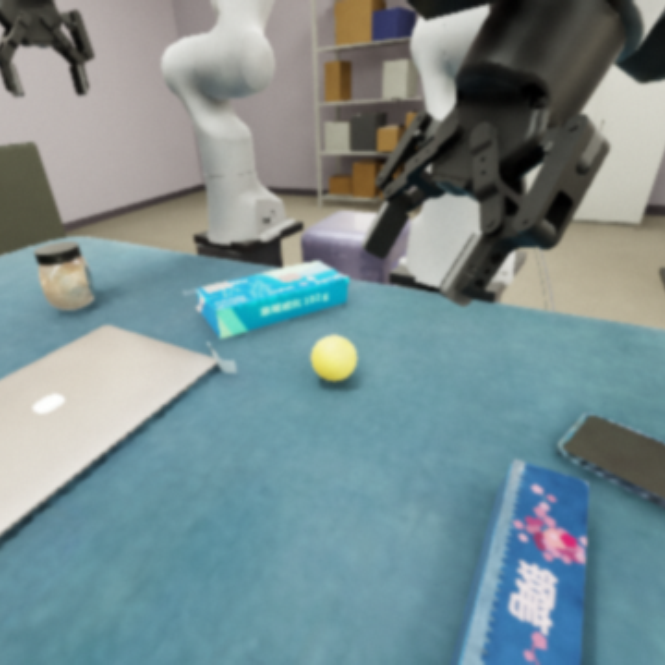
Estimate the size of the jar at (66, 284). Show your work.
Physical span: about 7.3 cm
Edges: (63, 264), (71, 309)
Apparent span = sqrt((71 - 63)^2 + (309 - 264)^2) = 46 px
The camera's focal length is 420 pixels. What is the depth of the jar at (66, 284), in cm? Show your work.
Distance = focal length * physical span / apparent span = 420 * 7.3 / 46 = 66.7 cm
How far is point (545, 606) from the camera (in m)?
0.229
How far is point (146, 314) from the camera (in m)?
0.665
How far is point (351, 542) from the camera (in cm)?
30.8
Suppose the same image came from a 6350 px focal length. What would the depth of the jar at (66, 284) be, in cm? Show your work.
Distance = focal length * physical span / apparent span = 6350 * 7.3 / 46 = 1007.7 cm
